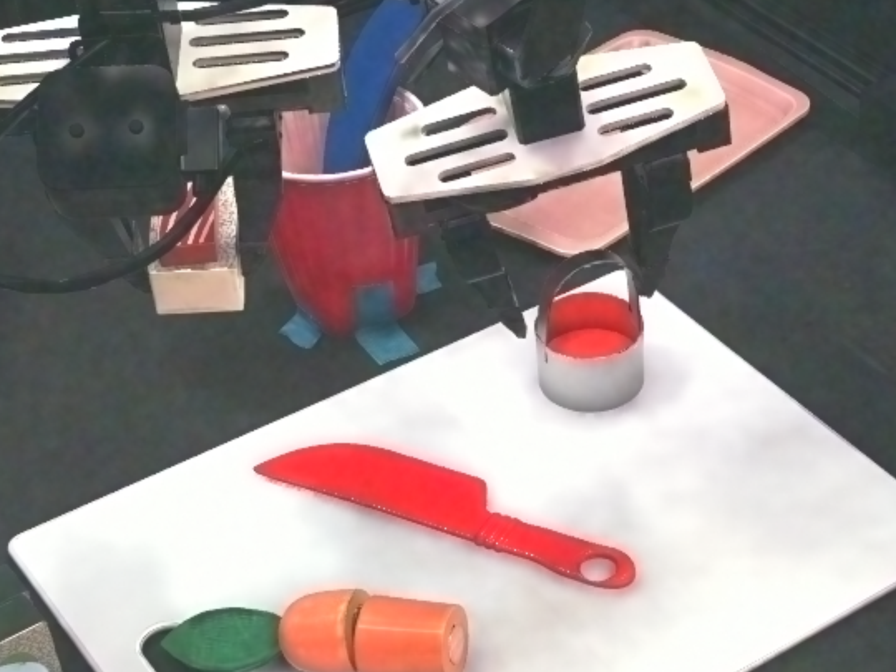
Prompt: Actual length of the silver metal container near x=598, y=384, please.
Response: Looks like 82 mm.

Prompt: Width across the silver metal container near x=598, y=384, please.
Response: Maybe 57 mm.

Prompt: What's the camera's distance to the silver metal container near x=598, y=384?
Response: 994 mm from the camera.

